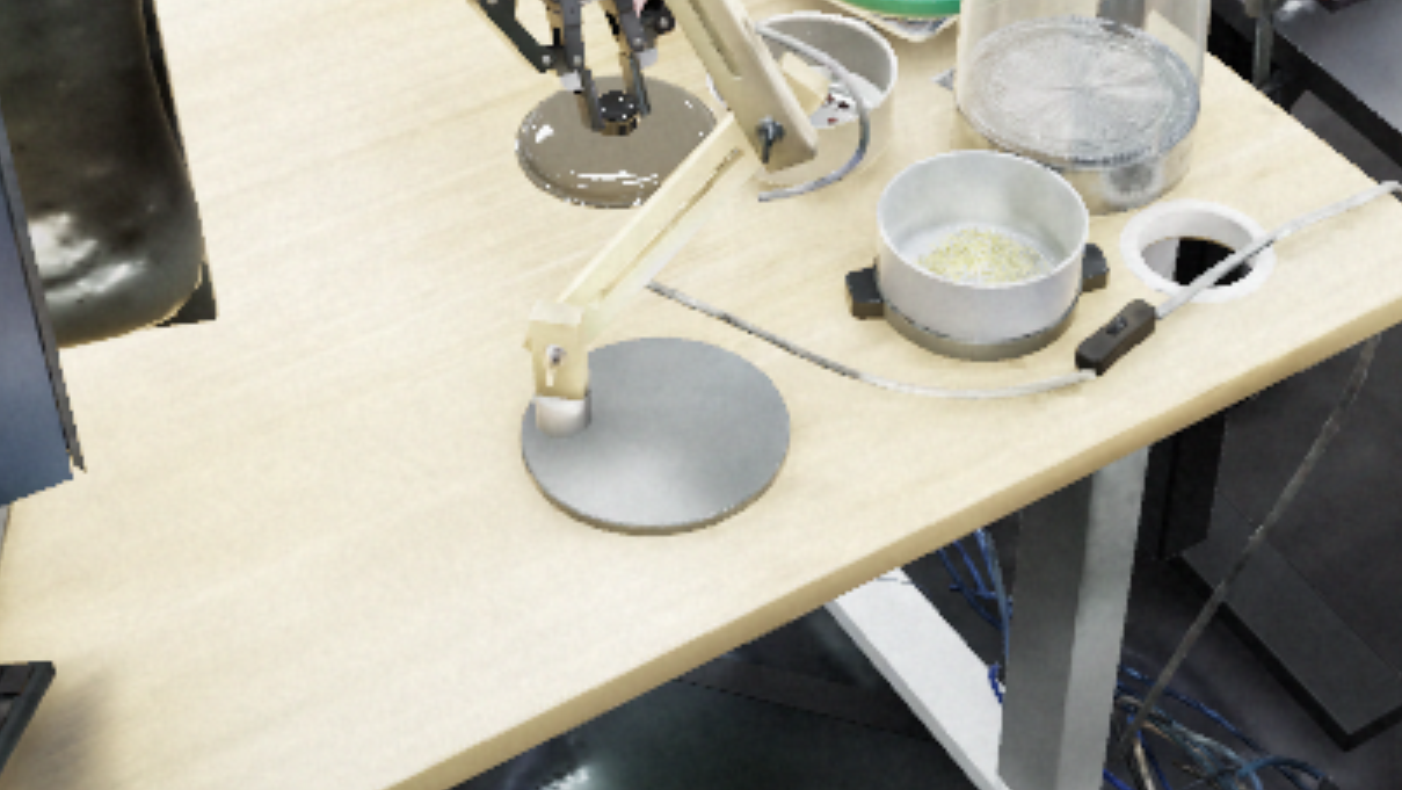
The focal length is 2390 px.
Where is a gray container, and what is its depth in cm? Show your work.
Location: (965, 179)
Opposite edges: (877, 213), (1081, 298)
Apparent size = sqrt((1081 - 877)**2 + (298 - 213)**2) = 221 px
Actual size ~ 13.1 cm
Distance from the camera = focal length * actual size / apparent size = 2390 * 13.1 / 221 = 141.7 cm
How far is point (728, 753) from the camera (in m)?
2.134
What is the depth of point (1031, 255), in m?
1.451
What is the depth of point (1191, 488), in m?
2.184
